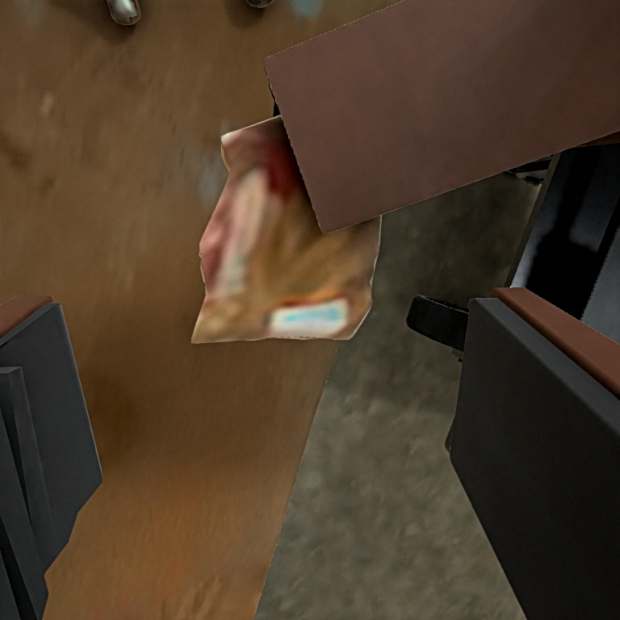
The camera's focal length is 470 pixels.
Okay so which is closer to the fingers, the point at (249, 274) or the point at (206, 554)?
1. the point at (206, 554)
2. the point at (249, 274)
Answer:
2. the point at (249, 274)
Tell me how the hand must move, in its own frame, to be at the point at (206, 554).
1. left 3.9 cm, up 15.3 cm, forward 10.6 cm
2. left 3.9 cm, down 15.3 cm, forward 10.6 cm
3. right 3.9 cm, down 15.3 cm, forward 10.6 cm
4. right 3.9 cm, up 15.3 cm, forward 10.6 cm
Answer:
2. left 3.9 cm, down 15.3 cm, forward 10.6 cm
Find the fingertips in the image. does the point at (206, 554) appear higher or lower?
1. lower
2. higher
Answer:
1. lower
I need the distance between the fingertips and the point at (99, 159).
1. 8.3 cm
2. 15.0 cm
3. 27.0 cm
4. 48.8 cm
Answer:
2. 15.0 cm
